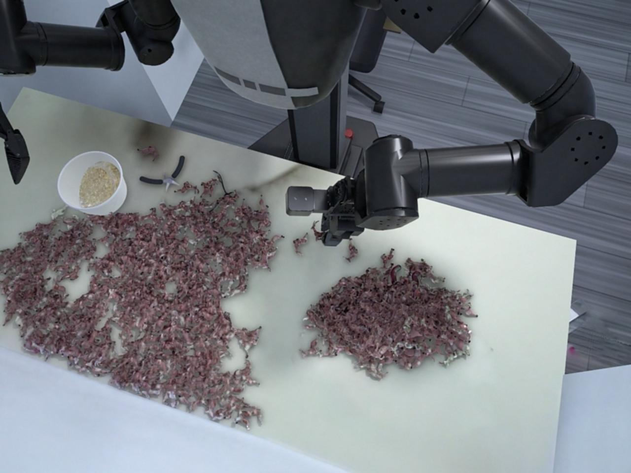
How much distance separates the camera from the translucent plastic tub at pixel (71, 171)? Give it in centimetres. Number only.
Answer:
110.4
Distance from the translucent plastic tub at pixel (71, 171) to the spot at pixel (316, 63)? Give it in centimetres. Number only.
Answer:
68.5
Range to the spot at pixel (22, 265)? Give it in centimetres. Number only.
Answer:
107.4
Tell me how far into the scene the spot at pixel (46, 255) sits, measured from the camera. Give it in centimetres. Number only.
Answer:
107.8
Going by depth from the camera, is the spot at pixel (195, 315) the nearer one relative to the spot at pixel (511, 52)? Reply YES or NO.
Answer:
NO
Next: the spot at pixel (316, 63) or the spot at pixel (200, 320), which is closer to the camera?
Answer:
spot at pixel (316, 63)
